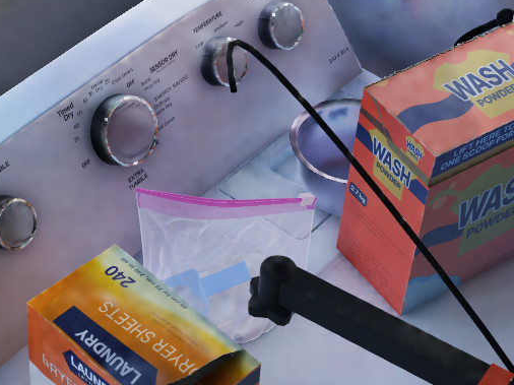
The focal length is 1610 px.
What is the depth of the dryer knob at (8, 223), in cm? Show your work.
True size ≈ 4.9 cm
Edges: (8, 195), (8, 249)
Size in pixels = 249 - 195 = 54 px
Distance from the camera = focal length * true size / size in pixels = 1610 * 4.9 / 54 = 146.1 cm
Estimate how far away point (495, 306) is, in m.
1.555
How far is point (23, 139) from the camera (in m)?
1.473
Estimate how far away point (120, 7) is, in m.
1.990
